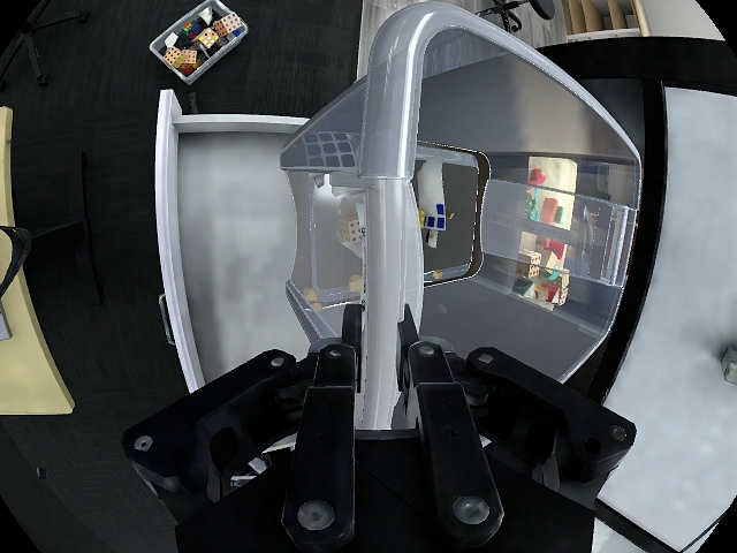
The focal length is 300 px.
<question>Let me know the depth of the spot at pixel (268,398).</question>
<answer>Roughly 9.2 cm.</answer>
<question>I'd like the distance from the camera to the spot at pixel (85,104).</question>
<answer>Roughly 63.0 cm.</answer>
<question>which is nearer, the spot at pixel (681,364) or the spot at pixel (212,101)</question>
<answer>The spot at pixel (681,364).</answer>
